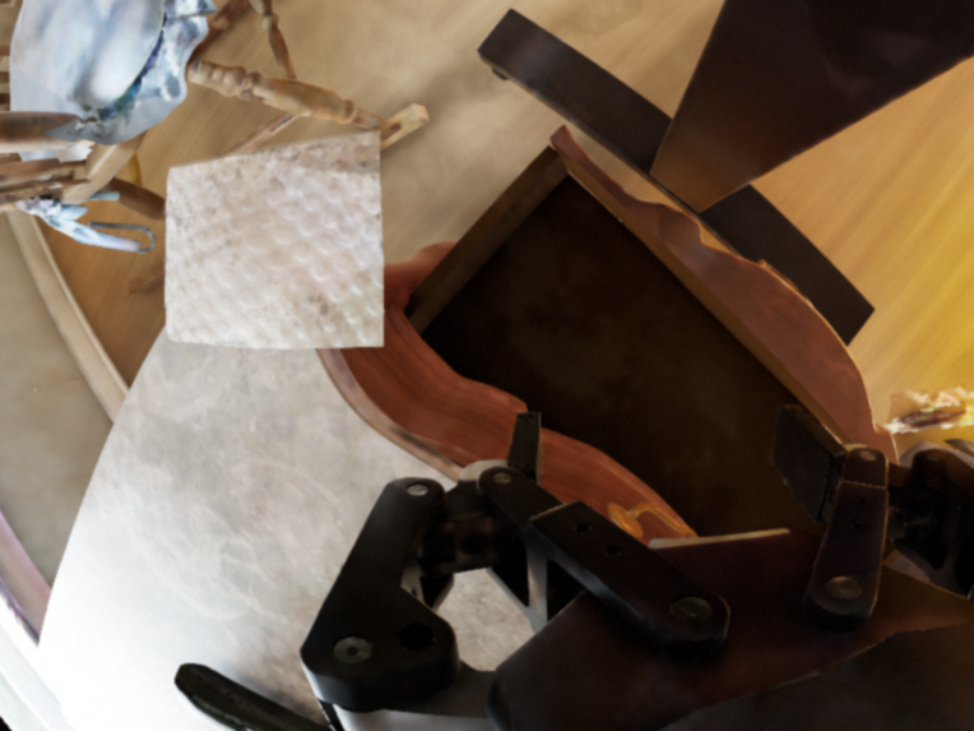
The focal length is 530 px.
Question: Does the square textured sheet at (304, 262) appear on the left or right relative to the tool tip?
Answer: left

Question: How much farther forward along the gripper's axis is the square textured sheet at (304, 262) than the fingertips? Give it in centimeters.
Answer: about 3.7 cm

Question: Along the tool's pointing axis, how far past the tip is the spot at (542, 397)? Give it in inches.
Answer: about 10.1 in

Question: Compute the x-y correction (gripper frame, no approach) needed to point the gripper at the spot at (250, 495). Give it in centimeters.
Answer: left by 17.7 cm; down by 5.9 cm

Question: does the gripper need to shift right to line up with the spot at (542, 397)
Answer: no

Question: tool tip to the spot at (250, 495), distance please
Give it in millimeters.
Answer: about 189 mm

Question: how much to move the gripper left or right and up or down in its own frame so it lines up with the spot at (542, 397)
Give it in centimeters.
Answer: left by 4.6 cm; down by 9.3 cm

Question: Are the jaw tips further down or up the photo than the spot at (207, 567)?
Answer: up

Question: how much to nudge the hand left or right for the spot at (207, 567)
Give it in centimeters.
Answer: left by 22.1 cm

